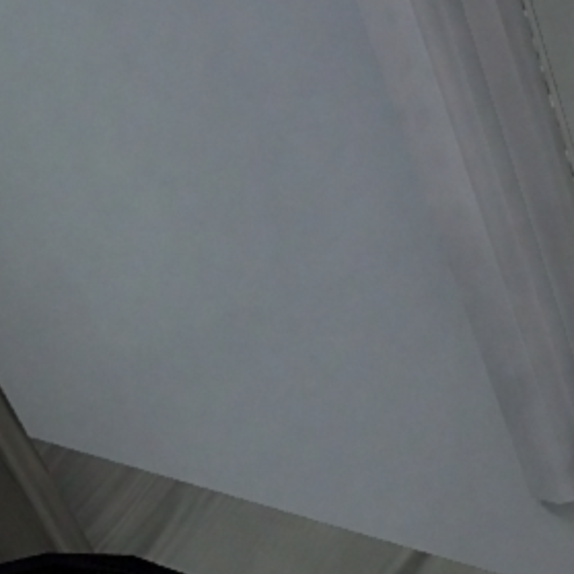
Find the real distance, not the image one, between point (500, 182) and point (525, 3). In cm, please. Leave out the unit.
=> 13
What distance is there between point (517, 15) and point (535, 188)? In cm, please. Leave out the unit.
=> 11
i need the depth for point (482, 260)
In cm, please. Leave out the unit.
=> 146
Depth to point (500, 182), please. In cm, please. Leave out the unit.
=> 147
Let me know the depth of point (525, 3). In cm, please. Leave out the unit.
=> 153
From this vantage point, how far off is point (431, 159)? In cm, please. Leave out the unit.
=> 141
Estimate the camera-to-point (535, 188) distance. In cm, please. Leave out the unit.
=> 150
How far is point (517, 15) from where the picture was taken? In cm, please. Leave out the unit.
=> 153
